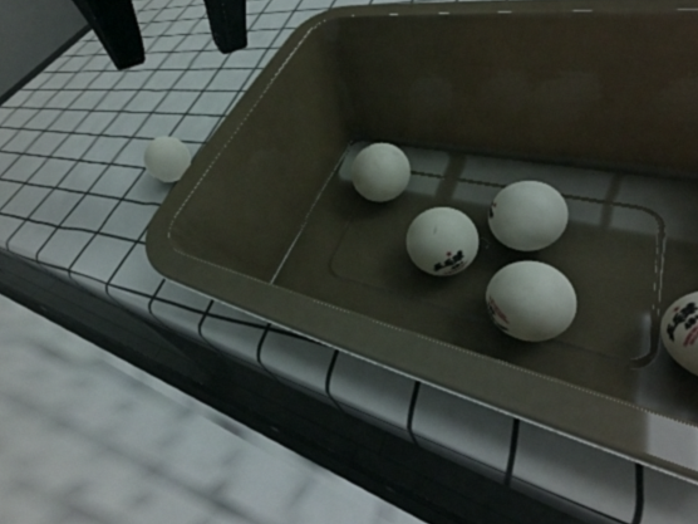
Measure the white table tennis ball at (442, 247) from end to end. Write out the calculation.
Physical size ≈ 3.8 cm
Endpoints: (442, 207), (442, 275)
Size in the image = 275 - 207 = 68 px
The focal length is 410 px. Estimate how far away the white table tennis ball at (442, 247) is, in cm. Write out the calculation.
Distance = focal length * physical size / size in the image = 410 * 3.8 / 68 = 22.9 cm
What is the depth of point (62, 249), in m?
0.360
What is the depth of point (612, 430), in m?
0.115
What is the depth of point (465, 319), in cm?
23.2
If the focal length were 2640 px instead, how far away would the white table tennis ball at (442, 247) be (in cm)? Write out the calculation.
Distance = focal length * physical size / size in the image = 2640 * 3.8 / 68 = 147.5 cm
